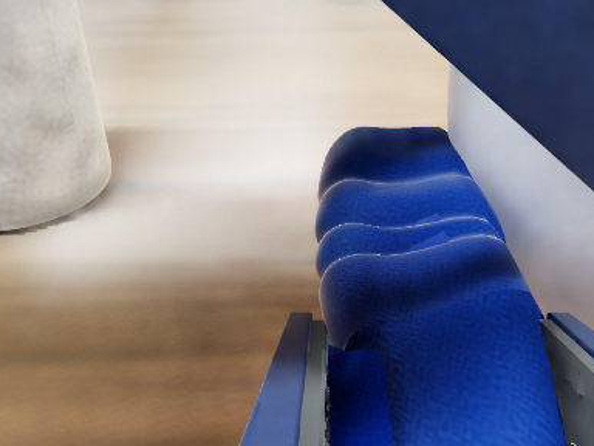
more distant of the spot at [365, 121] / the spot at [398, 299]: spot at [365, 121]
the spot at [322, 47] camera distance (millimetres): 430
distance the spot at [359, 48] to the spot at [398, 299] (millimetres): 339
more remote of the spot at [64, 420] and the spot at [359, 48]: spot at [359, 48]
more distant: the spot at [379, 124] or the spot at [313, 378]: spot at [379, 124]
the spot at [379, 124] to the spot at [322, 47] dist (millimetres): 126
